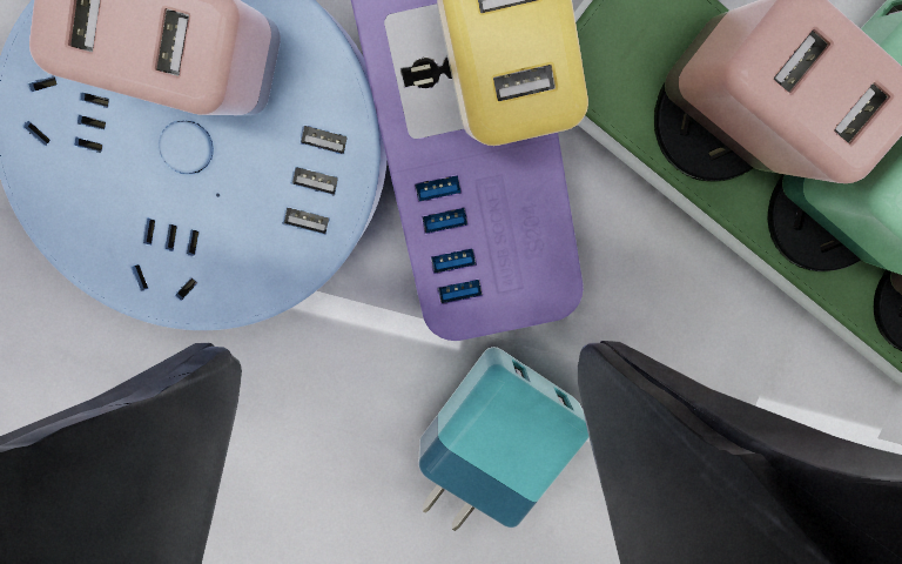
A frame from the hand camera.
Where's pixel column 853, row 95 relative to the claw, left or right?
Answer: The answer is right.
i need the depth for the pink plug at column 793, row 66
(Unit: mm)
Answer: Estimated at 145 mm.
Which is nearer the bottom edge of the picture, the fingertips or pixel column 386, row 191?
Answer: The fingertips are closer to the bottom edge than pixel column 386, row 191.
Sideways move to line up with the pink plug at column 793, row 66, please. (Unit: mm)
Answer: Something like 84 mm to the right.
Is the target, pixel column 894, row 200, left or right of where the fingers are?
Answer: Confirmed: right.
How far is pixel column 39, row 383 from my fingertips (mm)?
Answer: The gap is 169 mm.
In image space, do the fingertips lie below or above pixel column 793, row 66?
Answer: In the frame, the fingertips are below pixel column 793, row 66.
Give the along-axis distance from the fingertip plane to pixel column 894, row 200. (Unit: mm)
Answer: Still 23 mm.
